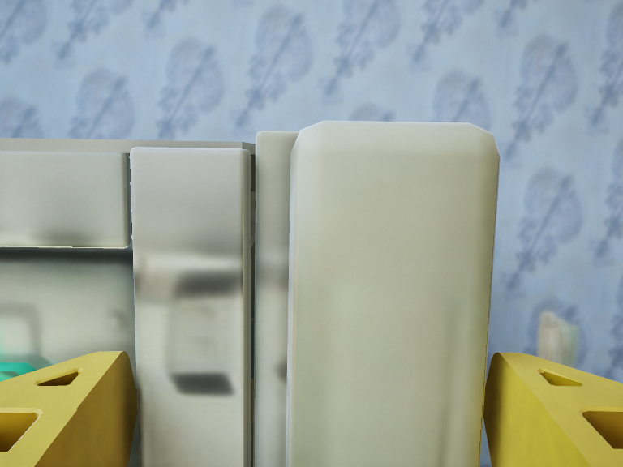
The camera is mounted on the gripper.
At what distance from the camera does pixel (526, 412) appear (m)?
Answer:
0.080 m.
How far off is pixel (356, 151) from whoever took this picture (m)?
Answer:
0.082 m.
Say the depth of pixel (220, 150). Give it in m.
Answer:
0.086 m.
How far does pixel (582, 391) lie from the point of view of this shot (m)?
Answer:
0.079 m.
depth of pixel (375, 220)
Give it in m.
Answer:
0.083 m.
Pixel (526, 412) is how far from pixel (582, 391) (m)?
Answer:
0.008 m.
